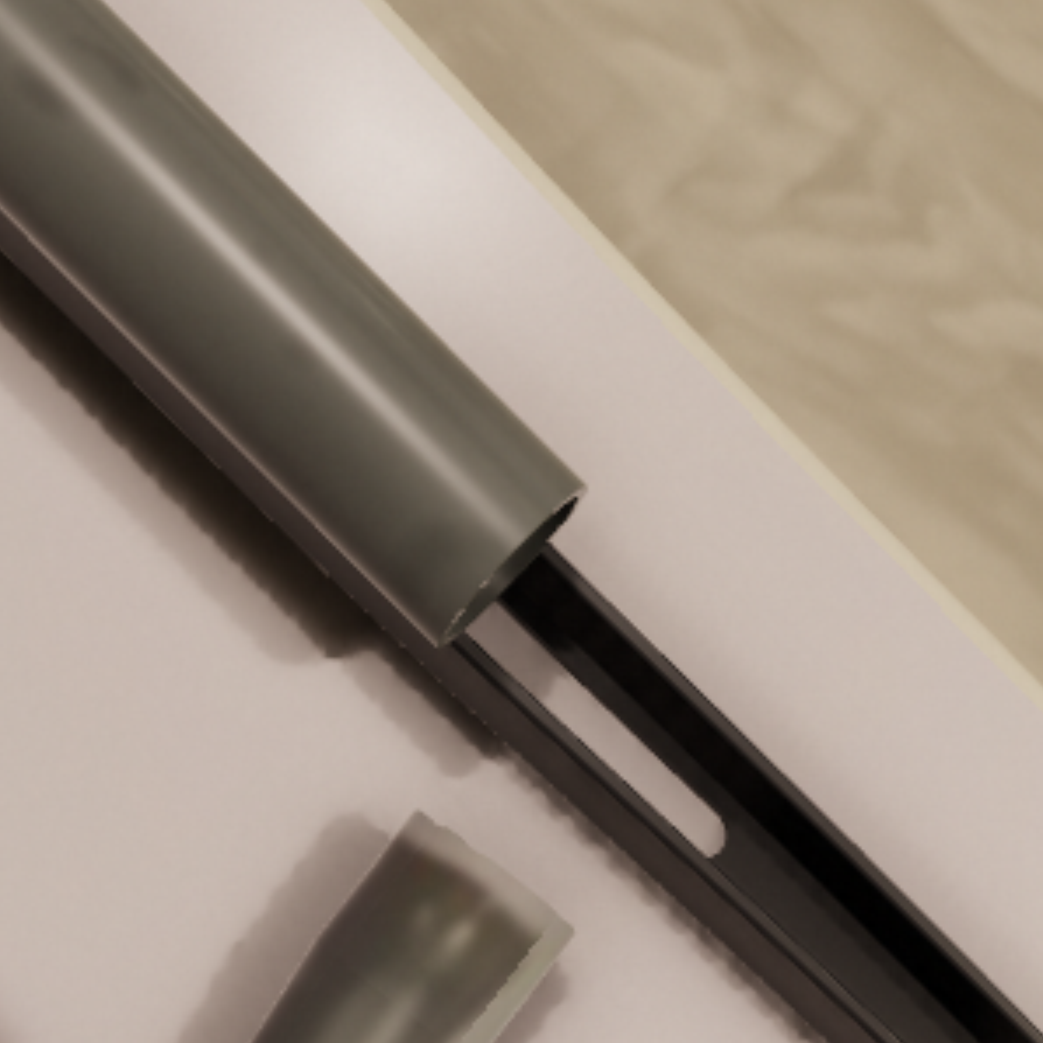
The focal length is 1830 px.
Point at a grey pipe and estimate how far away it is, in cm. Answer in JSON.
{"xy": [428, 523], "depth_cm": 20.7}
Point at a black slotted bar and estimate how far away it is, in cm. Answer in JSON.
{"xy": [932, 1002], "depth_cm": 24.2}
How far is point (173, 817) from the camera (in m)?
0.233
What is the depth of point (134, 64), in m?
0.213
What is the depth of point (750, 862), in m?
0.241
